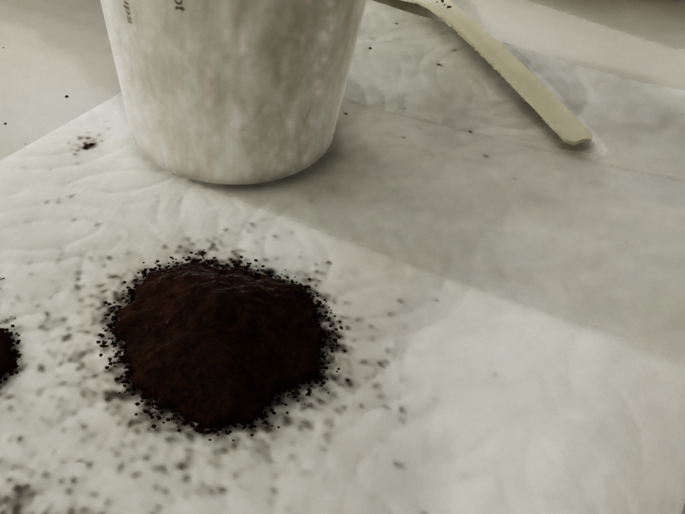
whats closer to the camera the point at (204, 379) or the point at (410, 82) The point at (204, 379), by the look of it.
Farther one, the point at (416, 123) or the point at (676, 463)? The farther one is the point at (416, 123).
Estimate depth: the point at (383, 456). 137 mm, roughly.
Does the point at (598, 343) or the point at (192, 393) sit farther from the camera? My answer is the point at (598, 343).
